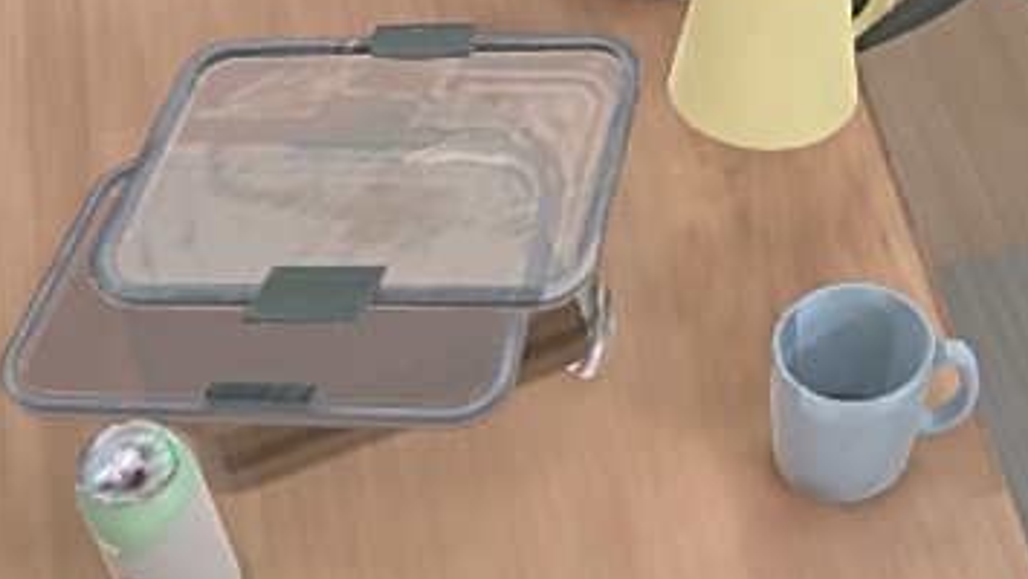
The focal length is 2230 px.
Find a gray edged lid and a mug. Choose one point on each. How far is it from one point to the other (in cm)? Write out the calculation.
Gray edged lid: at (302, 146), depth ≈ 133.2 cm
Mug: at (820, 357), depth ≈ 123.9 cm
Offset across the image ≈ 32.8 cm
Depth offset = 133.2 − 123.9 = 9.3 cm
Total distance = √(offset across the image² + depth offset²) = √(32.8² + 9.3²) = 34.1 cm
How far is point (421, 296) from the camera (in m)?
1.237
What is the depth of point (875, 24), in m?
1.308
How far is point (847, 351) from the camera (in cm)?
123.8
